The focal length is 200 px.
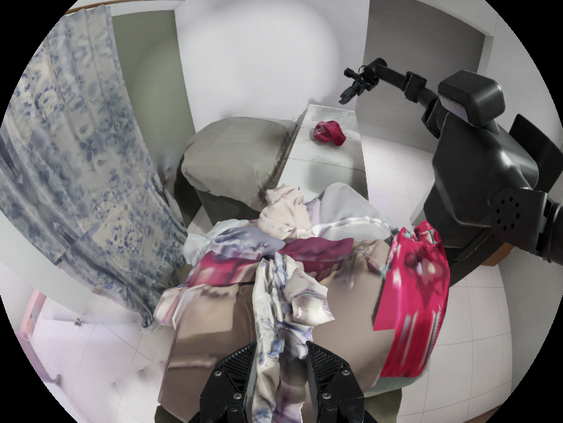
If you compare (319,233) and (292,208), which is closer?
(319,233)

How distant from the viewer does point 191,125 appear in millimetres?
1684

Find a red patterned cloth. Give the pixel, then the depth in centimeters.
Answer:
(412,257), 23.5 centimeters

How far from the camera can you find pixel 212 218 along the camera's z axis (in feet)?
4.476

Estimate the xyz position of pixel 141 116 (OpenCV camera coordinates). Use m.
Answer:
(-0.983, -0.665, 1.068)

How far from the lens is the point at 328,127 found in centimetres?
85.7

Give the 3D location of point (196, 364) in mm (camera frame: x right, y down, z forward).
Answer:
(-89, 160, 157)

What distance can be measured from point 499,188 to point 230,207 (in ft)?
3.945

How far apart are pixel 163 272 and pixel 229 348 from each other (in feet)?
5.261

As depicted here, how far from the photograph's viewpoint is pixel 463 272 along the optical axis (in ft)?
1.784

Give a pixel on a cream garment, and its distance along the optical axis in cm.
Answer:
(289, 203), 32.0 cm

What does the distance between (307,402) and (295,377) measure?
0.075m

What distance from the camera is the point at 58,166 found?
49.7 cm

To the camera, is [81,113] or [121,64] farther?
[121,64]

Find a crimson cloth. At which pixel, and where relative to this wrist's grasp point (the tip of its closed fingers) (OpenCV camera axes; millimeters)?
(323, 134), offset (204, -492, 775)

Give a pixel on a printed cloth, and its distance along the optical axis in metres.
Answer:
[278,302], 0.170 metres

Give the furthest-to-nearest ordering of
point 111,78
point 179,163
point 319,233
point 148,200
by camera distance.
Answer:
1. point 179,163
2. point 148,200
3. point 111,78
4. point 319,233

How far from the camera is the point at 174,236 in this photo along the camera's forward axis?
156.8 centimetres

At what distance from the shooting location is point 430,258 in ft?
0.821

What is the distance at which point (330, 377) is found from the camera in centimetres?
9.3

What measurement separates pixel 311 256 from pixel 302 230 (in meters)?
0.050
